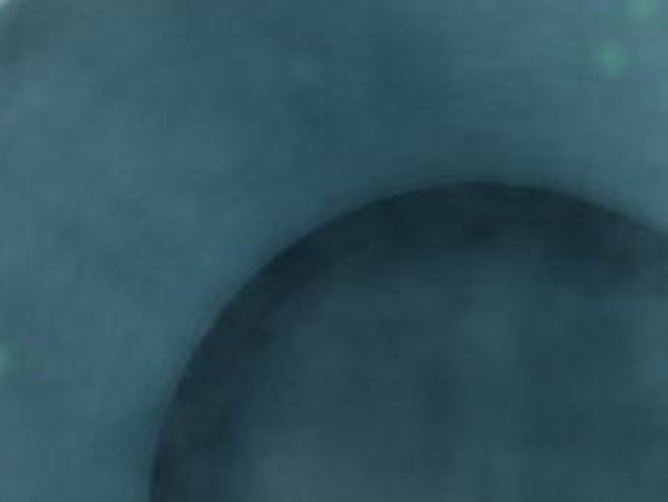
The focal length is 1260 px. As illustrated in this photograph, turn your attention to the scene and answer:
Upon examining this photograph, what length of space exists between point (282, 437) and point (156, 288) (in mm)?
27

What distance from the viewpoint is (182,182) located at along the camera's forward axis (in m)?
0.092

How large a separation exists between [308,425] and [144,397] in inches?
0.71

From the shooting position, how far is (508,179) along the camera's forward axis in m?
0.121

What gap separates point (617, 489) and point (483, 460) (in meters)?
0.013

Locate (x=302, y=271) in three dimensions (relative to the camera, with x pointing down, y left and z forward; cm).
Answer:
(0.2, 0.3, 12.5)

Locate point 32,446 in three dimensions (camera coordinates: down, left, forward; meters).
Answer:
(0.013, 0.021, 0.087)

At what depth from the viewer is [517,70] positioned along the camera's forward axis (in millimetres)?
95

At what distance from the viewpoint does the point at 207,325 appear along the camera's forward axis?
0.121 metres

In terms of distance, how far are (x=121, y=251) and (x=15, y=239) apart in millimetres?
17

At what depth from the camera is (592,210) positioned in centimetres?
12.3

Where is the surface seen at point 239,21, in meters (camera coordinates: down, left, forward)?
(-0.014, 0.006, 0.078)

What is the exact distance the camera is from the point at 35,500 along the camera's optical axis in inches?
3.49

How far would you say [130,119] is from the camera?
7.9 centimetres

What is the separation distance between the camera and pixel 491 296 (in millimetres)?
124

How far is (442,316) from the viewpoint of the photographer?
0.124 meters
